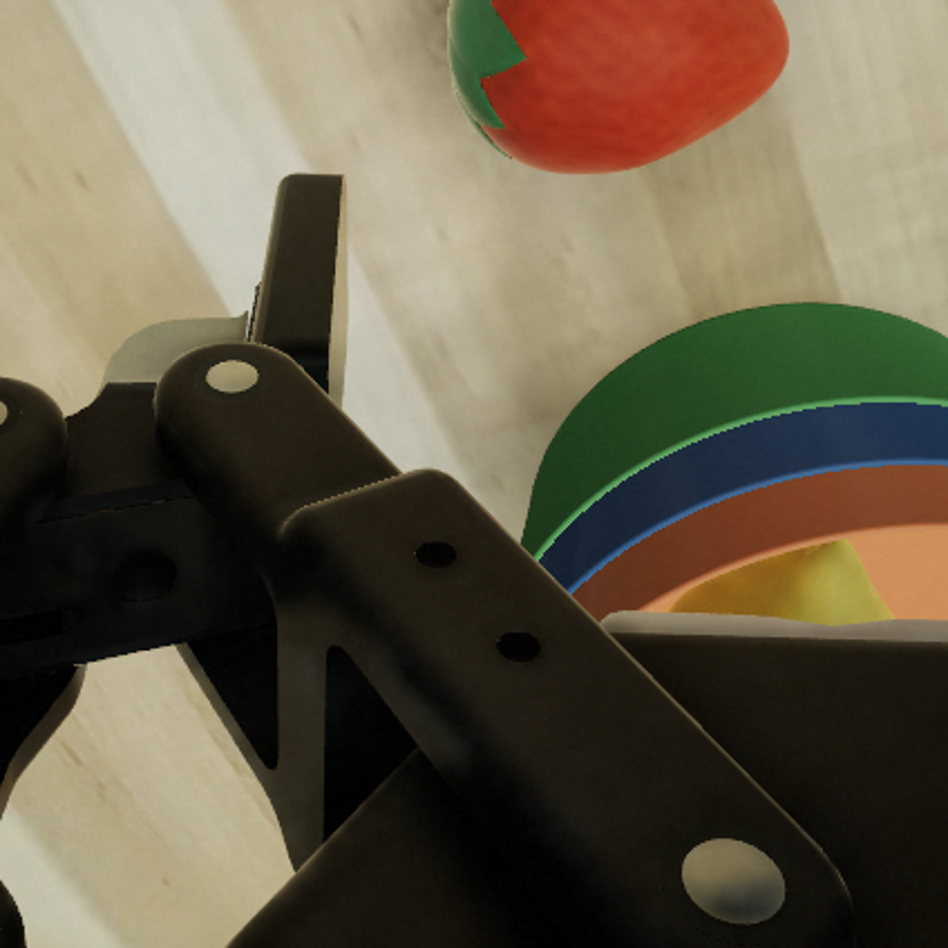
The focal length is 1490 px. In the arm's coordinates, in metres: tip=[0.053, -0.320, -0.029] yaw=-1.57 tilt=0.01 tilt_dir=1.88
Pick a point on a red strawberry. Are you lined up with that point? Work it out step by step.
Red strawberry: at (669, 36)
Where the gripper would land: (612, 86)
Error right in the image ≈ 0.008 m
Error up in the image ≈ 0.006 m
Image right, in the arm's axes = (cos(yaw), sin(yaw)) = (cos(-1.57), sin(-1.57)) = (0.001, -1.000)
Image up, in the arm's axes = (-sin(yaw), cos(yaw)) = (1.000, 0.001)
Move = error right × image right + error up × image up = 0.008 × (0.001, -1.000) + 0.006 × (1.000, 0.001) = (0.006, -0.008) m
New position = tip + move = (0.053, -0.320) + (0.006, -0.008) = (0.059, -0.328) m
Length of the move = √(0.006² + (-0.008)²) = 0.010 m
Lined up (within 0.02 m)? 0.010 < 0.02, so yes
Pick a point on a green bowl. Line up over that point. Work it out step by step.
Green bowl: at (765, 349)
Where the gripper would land: (612, 86)
Error right in the image ≈ 0.034 m
Error up in the image ≈ -0.055 m
Image right, in the arm's axes = (cos(yaw), sin(yaw)) = (cos(-1.57), sin(-1.57)) = (0.001, -1.000)
Image up, in the arm's axes = (-sin(yaw), cos(yaw)) = (1.000, 0.001)
Move = error right × image right + error up × image up = 0.034 × (0.001, -1.000) + (-0.055) × (1.000, 0.001) = (-0.055, -0.034) m
New position = tip + move = (0.053, -0.320) + (-0.055, -0.034) = (-0.002, -0.354) m
Length of the move = √((-0.055)² + (-0.034)²) = 0.065 m
Already lined up (within 0.02 m)? 0.065 ≥ 0.02, so no
